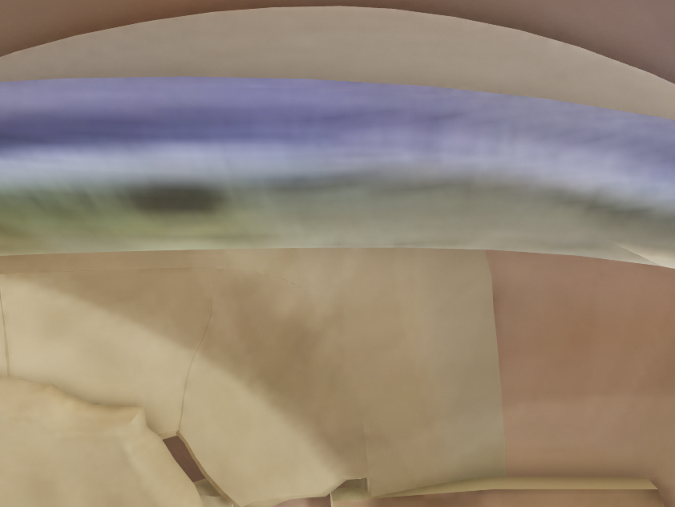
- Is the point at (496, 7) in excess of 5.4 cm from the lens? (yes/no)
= Yes.
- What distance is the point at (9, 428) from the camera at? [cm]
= 9.2
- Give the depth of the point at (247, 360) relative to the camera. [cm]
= 9.5
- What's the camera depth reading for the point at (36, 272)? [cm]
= 9.5
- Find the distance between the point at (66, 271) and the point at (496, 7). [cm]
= 5.8
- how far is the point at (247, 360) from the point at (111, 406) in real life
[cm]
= 1.6
